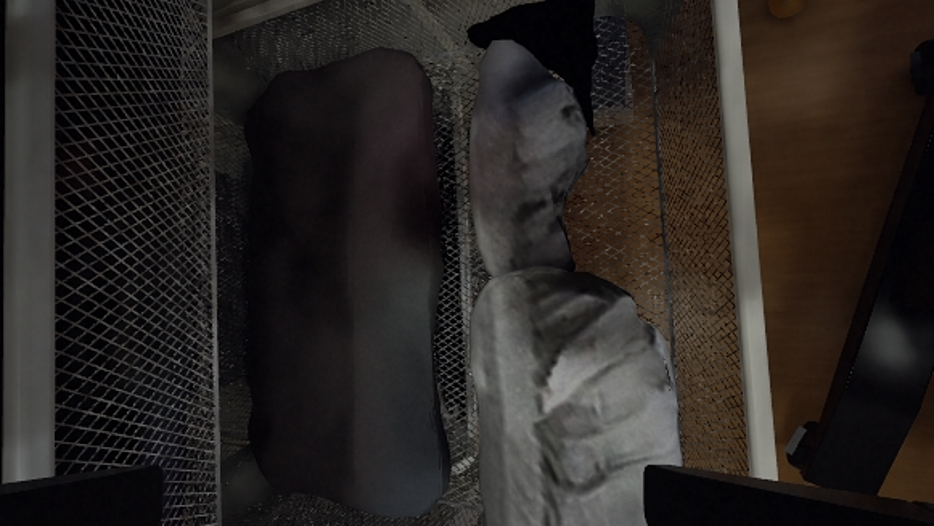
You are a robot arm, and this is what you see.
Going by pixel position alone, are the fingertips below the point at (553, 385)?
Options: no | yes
yes
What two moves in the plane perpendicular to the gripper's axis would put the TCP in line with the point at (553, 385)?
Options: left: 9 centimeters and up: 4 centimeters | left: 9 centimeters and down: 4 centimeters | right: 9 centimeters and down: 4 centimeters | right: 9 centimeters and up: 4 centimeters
right: 9 centimeters and down: 4 centimeters
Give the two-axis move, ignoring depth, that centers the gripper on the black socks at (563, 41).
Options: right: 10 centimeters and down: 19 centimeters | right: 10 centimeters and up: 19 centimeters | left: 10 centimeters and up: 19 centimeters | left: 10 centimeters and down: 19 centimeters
right: 10 centimeters and up: 19 centimeters
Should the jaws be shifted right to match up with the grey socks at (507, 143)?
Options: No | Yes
Yes
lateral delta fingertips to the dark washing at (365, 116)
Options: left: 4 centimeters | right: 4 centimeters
left: 4 centimeters
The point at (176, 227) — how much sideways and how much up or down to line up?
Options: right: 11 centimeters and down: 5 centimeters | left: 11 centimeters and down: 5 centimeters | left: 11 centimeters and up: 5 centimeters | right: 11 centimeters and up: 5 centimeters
left: 11 centimeters and up: 5 centimeters
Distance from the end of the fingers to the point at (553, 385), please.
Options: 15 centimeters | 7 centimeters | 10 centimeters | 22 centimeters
22 centimeters
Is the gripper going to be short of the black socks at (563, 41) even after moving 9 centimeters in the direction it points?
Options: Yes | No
Yes
